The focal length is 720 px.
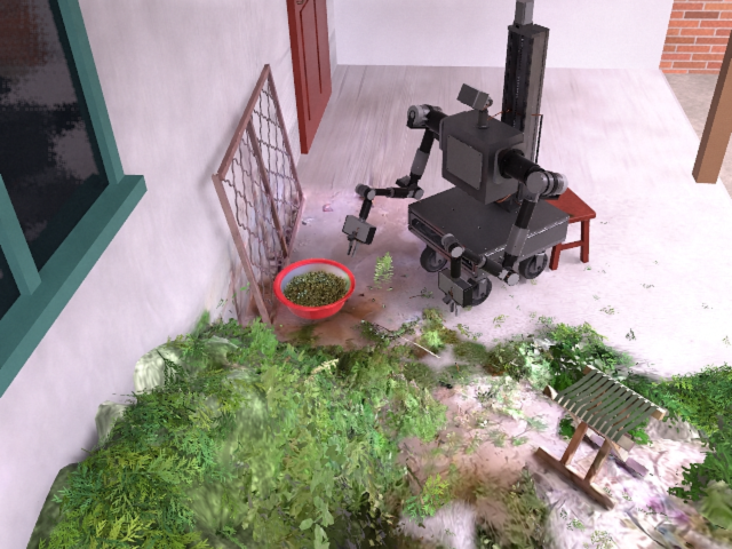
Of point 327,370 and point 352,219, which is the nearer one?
point 327,370

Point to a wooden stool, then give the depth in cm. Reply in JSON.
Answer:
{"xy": [618, 448], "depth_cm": 244.8}

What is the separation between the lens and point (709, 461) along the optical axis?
98.85 inches

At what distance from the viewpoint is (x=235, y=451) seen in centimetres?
217.2

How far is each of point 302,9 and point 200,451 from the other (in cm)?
299.7

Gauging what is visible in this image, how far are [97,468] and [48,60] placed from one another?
3.347 feet

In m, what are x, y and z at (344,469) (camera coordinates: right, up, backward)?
(-0.071, -0.658, -2.425)

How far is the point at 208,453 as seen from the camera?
2111mm

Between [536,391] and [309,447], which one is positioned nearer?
[309,447]

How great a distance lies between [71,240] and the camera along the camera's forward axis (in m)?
1.80

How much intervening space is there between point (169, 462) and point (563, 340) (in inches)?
73.18

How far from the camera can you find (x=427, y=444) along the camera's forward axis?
2704 millimetres

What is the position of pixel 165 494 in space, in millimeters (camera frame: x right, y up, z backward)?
(-514, -564, -1841)

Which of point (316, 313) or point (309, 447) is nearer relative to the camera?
point (309, 447)

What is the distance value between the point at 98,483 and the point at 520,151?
78.55 inches

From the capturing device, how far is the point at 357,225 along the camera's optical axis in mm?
3287

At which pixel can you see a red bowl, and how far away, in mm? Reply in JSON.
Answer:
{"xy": [307, 268], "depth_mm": 3467}

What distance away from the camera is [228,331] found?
2617 millimetres

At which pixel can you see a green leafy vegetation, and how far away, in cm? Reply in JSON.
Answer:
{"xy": [367, 382], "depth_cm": 289.2}

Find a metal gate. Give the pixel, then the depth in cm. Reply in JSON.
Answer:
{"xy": [259, 300], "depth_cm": 310.8}

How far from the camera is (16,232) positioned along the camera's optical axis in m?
1.56
